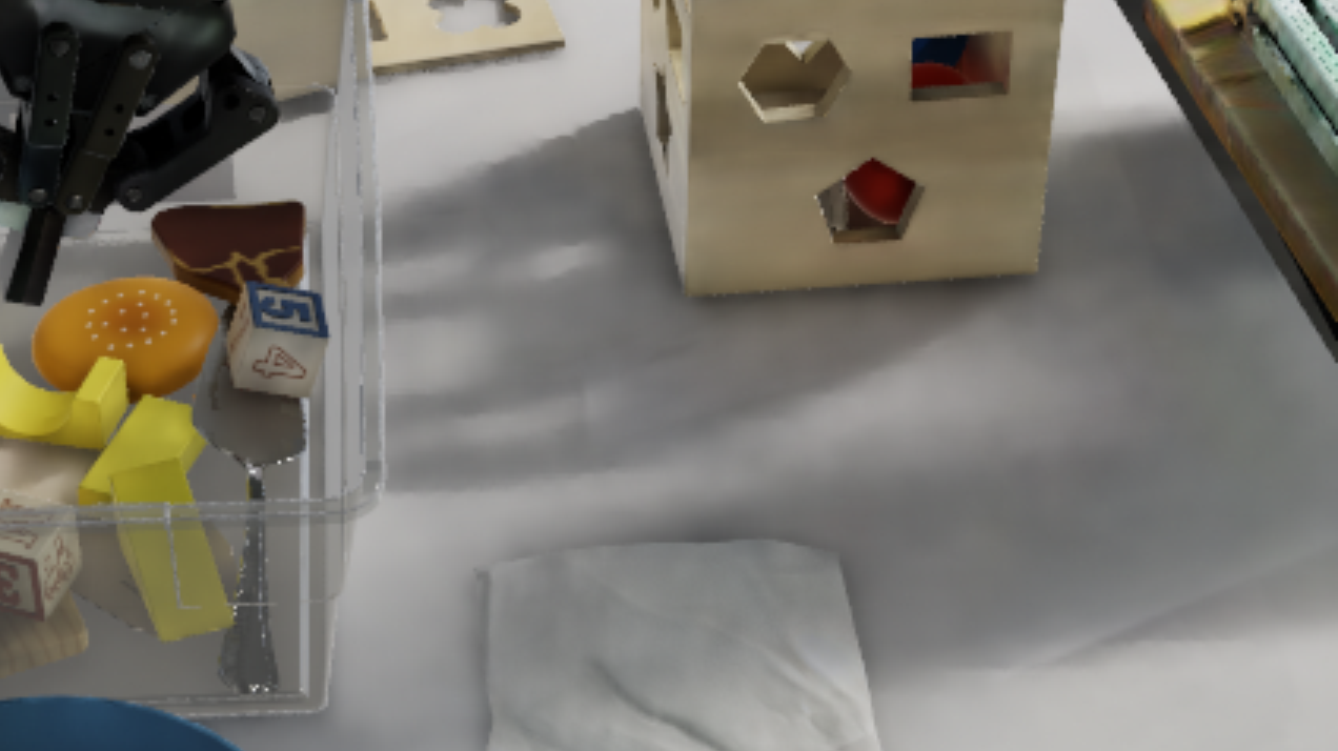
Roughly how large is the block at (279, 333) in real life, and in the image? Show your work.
Actual size ≈ 4.1 cm
Endpoints: (269, 394), (287, 287)
Apparent size = √((287 - 269)² + (394 - 287)²) = 109 px
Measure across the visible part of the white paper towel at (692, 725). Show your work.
Actual size ≈ 12.7 cm
Endpoints: (492, 725), (874, 725)
Apparent size = 874 - 492 = 382 px
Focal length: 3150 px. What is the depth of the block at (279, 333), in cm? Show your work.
Distance from the camera = focal length · actual size / apparent size = 3150 · 4.1 / 109 = 118.5 cm
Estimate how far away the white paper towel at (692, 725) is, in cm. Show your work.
Distance from the camera = focal length · actual size / apparent size = 3150 · 12.7 / 382 = 104.7 cm
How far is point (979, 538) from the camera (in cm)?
112.7
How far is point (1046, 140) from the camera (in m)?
1.207
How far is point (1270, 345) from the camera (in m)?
1.205
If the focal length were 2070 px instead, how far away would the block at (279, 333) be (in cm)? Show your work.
Distance from the camera = focal length · actual size / apparent size = 2070 · 4.1 / 109 = 77.9 cm
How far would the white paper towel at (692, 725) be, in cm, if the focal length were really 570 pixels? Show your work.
Distance from the camera = focal length · actual size / apparent size = 570 · 12.7 / 382 = 19.0 cm
